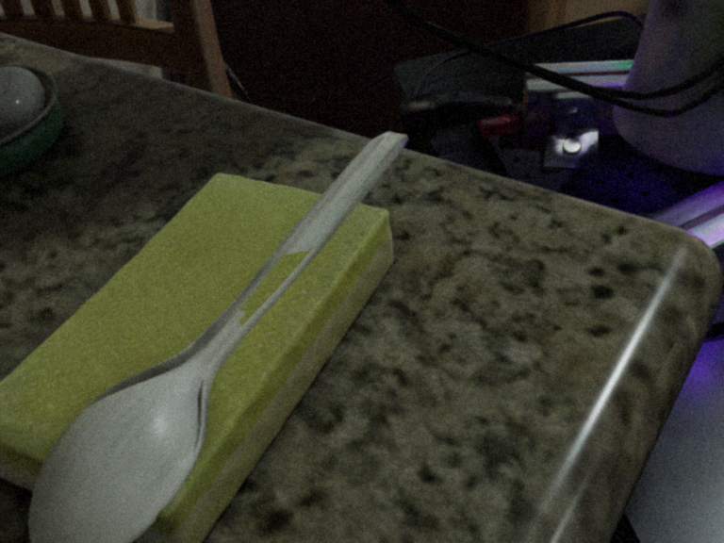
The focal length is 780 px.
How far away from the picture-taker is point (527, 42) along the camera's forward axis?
82.9 cm

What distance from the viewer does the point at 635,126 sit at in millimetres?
565

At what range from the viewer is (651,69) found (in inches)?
21.27

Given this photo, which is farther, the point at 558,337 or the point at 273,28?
the point at 273,28

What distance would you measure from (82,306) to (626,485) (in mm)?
157

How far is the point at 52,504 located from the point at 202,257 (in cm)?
8.6

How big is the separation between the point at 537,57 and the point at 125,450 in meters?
0.722

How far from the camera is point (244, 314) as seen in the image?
0.700 ft

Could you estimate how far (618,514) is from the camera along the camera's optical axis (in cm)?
20.1

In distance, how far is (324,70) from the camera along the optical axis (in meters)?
1.448

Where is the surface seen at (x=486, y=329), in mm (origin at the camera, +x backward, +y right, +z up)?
(-231, 37, -17)

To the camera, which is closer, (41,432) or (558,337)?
(41,432)

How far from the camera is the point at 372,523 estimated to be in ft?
0.619

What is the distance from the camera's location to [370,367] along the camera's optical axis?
22.5cm

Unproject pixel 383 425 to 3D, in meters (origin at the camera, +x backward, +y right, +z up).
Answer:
(-0.209, 0.006, -0.041)

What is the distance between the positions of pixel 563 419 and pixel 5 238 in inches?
8.22

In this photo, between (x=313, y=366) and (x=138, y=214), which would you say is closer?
(x=313, y=366)
